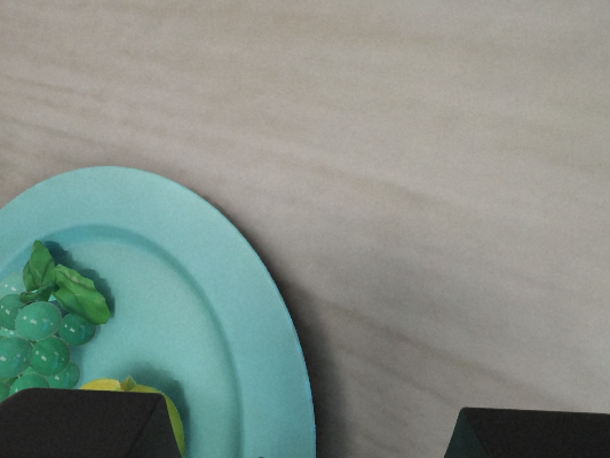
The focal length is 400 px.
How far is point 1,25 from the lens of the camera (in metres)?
0.27

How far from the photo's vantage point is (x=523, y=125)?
15.8 cm

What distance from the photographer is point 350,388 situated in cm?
16.6

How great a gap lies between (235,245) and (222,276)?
0.048 feet

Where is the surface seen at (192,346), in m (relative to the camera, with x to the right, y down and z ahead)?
(-0.052, 0.054, 0.183)

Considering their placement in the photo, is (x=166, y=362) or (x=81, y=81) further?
(x=81, y=81)

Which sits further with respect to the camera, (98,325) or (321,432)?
(98,325)

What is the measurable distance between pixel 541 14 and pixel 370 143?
0.264 ft

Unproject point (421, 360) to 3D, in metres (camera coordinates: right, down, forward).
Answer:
(0.045, 0.051, 0.159)

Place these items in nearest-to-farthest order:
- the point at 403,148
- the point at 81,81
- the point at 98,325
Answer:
1. the point at 403,148
2. the point at 98,325
3. the point at 81,81

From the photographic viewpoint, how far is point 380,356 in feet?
0.54

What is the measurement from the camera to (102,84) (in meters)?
0.23

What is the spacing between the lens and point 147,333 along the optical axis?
191 millimetres

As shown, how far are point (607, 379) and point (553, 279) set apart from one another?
3.6 centimetres

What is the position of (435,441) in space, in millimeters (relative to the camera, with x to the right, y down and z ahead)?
(49, 80, 154)

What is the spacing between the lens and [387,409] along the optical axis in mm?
161

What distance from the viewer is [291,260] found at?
18.1cm

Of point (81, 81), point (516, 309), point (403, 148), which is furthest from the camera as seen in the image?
point (81, 81)

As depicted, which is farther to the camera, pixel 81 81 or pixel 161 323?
pixel 81 81

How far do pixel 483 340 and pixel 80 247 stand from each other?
0.654 ft

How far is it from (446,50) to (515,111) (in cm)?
3.8

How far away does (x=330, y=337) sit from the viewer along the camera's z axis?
0.561 ft
